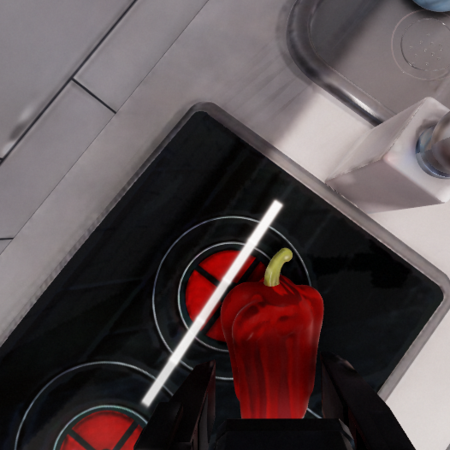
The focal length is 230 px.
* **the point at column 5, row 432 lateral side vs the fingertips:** left
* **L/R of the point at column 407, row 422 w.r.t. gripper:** right
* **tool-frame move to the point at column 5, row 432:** 6.2 inches to the left; 1.8 inches down; 1.3 inches forward
